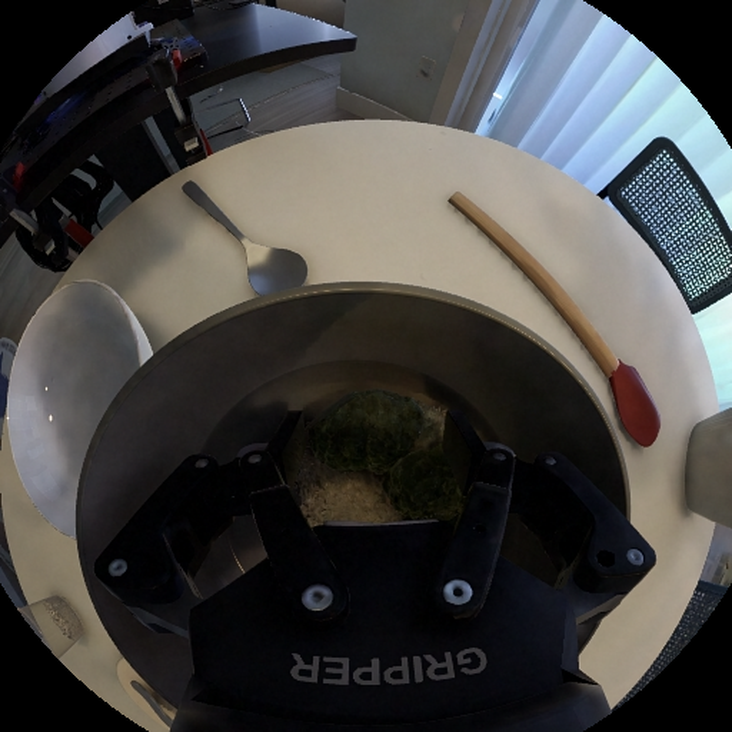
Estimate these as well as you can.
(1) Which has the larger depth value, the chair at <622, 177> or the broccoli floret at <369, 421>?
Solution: chair
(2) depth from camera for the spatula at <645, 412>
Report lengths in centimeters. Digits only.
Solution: 19
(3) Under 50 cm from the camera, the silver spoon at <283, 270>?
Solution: yes
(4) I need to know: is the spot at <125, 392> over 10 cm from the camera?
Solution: no
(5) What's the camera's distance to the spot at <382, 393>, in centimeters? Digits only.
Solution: 14
